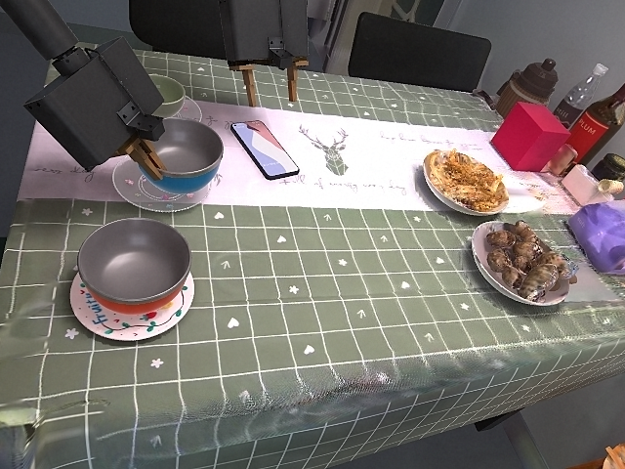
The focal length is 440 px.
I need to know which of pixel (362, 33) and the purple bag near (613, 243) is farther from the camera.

pixel (362, 33)

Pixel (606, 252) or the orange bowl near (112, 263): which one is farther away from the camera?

pixel (606, 252)

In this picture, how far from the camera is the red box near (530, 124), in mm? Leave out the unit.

977

